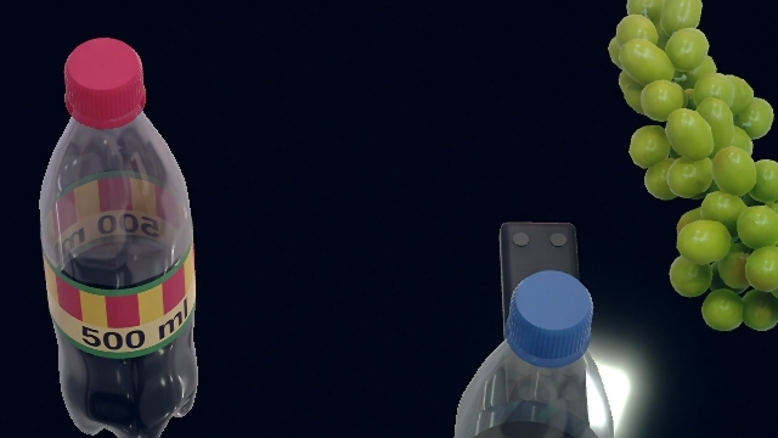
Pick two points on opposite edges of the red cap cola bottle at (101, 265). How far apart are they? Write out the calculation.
Physical size ≈ 6.3 cm
Edge pixels: (45, 271), (194, 257)
Size in the image = √((194 - 45)² + (271 - 257)²) = 150 px
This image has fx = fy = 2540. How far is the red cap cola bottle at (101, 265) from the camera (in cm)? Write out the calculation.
Distance = focal length · physical size / size in the image = 2540 · 6.3 / 150 = 106.7 cm
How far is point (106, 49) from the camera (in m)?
0.99
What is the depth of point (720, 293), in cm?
119.3
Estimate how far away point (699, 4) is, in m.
1.28
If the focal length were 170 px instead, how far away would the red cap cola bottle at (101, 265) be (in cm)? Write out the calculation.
Distance = focal length · physical size / size in the image = 170 · 6.3 / 150 = 7.1 cm
